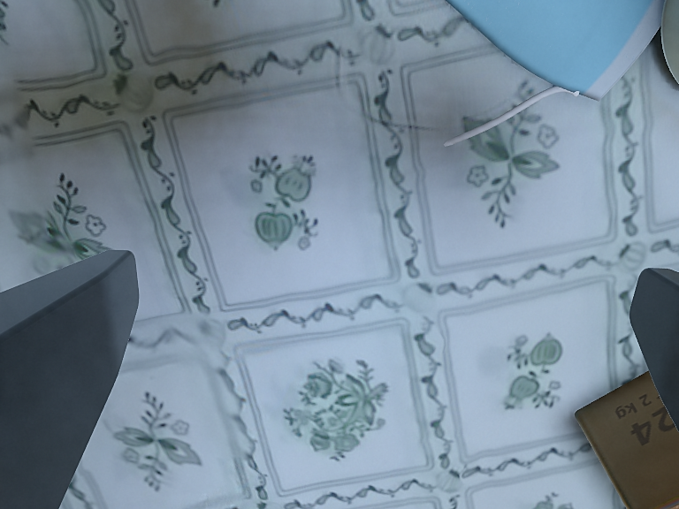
### Tell me the distance between the camera and the surface at (176, 239). Tell me briefly.
I'd say 254 millimeters.

### Tell me the distance from the viewpoint to the surface at (330, 147). Tell me briefly.
The depth is 238 millimeters.

### How far into the scene is the surface at (429, 453), counting from the camera? Tell me briefly.
297 millimeters or so.

